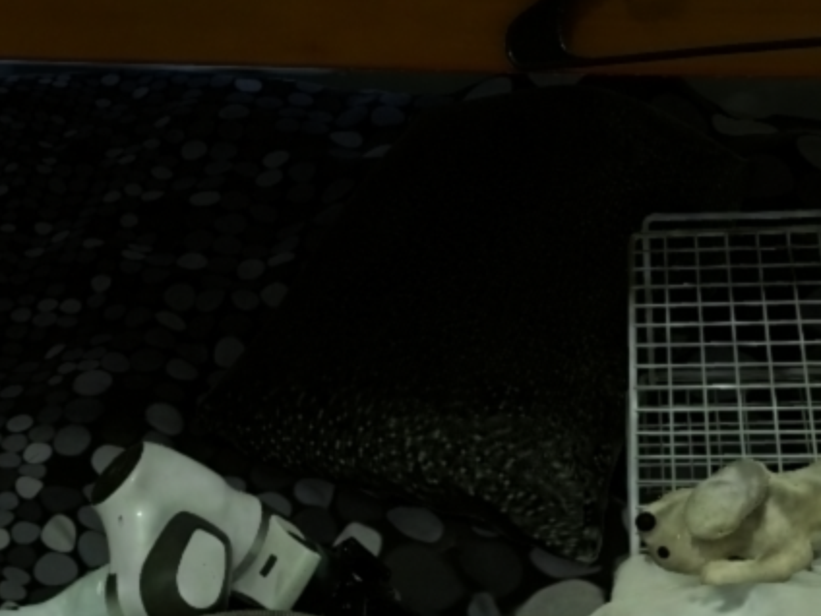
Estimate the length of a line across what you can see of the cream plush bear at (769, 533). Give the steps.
Real size ≈ 7.8 cm
Opposite edges: (768, 471), (771, 582)
Size in pixels = √((771 − 768)² + (582 − 471)²) = 111 px
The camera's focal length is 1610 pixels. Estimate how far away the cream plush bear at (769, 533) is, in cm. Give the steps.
Distance from the camera = focal length × real size ÷ size in pixels = 1610 × 7.8 ÷ 111 = 113.1 cm
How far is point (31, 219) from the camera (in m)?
2.138
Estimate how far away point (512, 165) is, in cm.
188.6
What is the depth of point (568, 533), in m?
1.627
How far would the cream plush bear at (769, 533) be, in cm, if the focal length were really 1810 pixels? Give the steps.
Distance from the camera = focal length × real size ÷ size in pixels = 1810 × 7.8 ÷ 111 = 127.2 cm
